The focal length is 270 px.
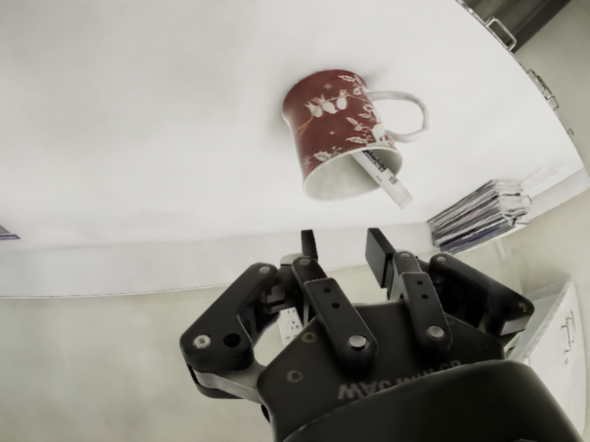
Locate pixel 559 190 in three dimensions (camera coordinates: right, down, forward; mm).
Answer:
(1321, -151, 896)

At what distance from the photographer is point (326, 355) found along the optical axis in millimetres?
75

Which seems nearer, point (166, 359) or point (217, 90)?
point (217, 90)

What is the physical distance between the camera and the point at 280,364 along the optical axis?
0.072 m

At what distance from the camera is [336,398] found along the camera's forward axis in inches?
2.35

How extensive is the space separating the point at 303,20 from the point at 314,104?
72 millimetres

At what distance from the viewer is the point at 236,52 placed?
0.182 metres

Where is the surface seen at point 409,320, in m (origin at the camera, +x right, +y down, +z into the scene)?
(0.040, 0.034, 0.084)

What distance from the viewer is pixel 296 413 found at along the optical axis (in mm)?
56

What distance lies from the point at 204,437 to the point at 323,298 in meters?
0.581

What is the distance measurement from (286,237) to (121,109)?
50.3 cm

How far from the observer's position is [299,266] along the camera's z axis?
11.9cm

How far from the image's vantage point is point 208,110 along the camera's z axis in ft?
0.774

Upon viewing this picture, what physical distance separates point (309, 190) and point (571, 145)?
0.869 meters

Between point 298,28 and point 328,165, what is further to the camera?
point 328,165

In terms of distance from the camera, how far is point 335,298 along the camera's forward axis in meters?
0.090

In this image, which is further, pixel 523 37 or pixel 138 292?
pixel 523 37
